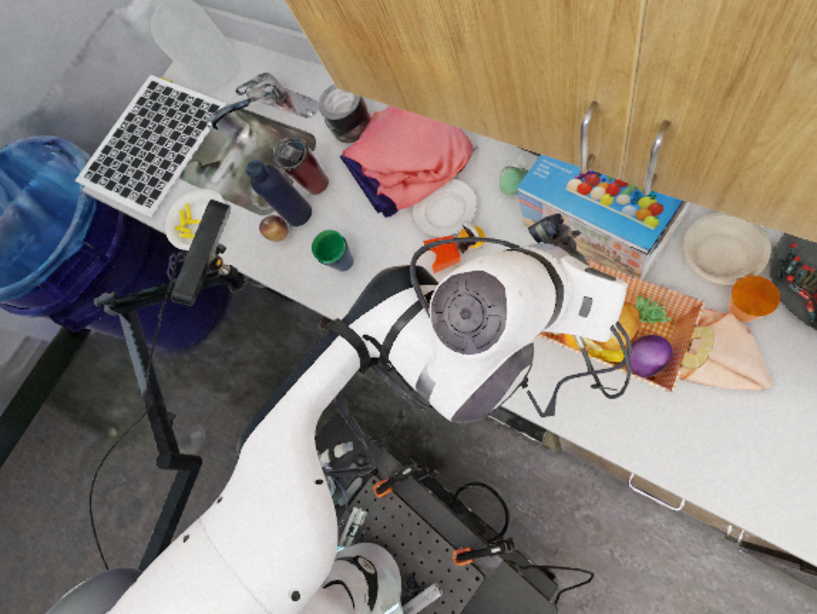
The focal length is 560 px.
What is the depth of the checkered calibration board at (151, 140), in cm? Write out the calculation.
True size: about 39.4 cm
Edge pixels: (113, 199), (187, 88)
Size in pixels = sqrt((187 - 113)^2 + (199 - 88)^2) = 133 px
Depth = focal length * true size / size in pixels = 560 * 39.4 / 133 = 165.9 cm
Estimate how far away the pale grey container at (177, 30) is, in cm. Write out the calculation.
True size: about 15.5 cm
Edge pixels: (170, 59), (212, 21)
Size in pixels = sqrt((212 - 170)^2 + (59 - 21)^2) = 57 px
Depth = focal length * true size / size in pixels = 560 * 15.5 / 57 = 152.3 cm
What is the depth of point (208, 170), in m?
1.697
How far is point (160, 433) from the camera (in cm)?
91.6
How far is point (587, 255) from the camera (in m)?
1.185
